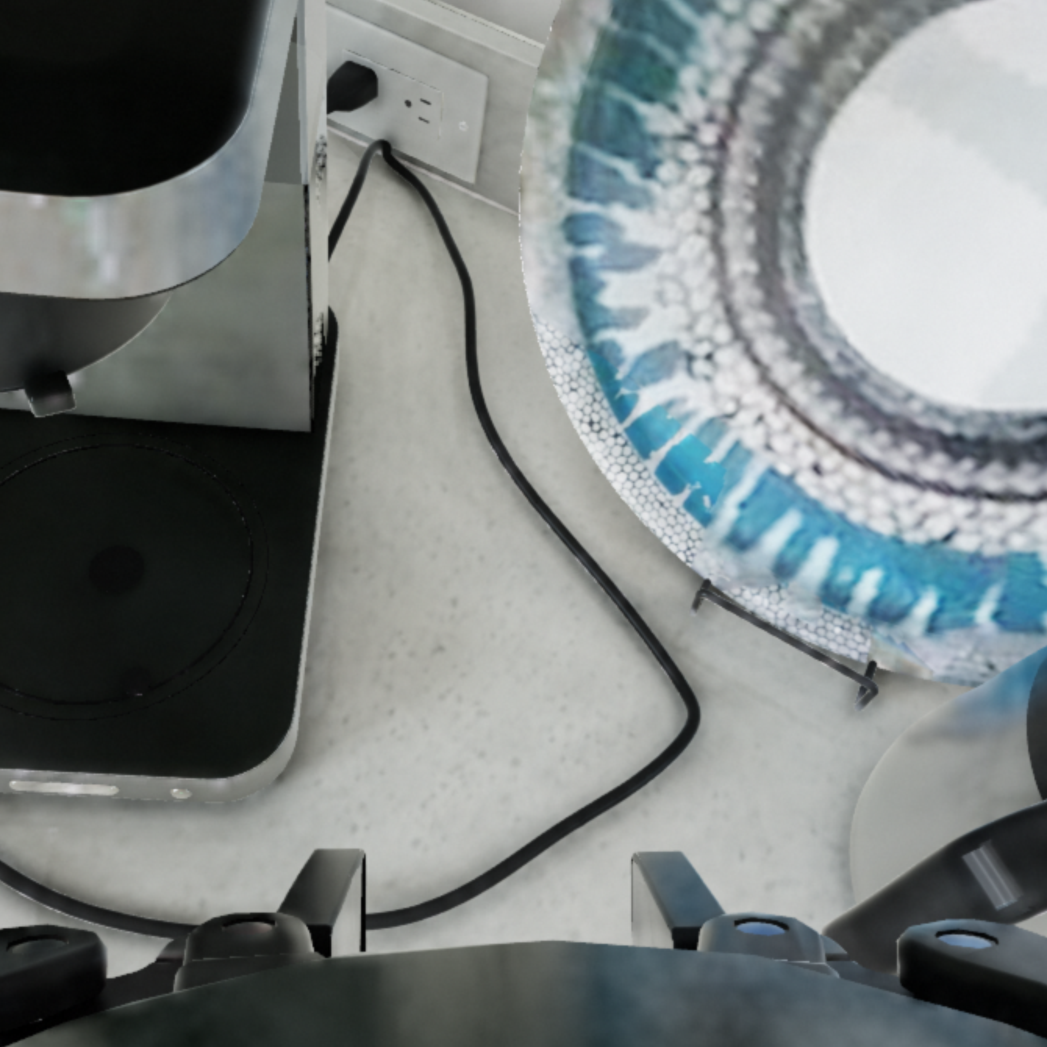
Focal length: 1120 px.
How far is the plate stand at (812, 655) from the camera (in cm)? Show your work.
Physical size ~ 9.0 cm
Edges: (699, 589), (877, 693)
Size in pixels = sqrt((877 - 699)**2 + (693 - 589)**2) = 206 px
Depth = focal length * physical size / size in pixels = 1120 * 9.0 / 206 = 48.9 cm
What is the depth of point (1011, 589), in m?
0.511
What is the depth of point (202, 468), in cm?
51.5
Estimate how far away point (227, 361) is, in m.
0.494
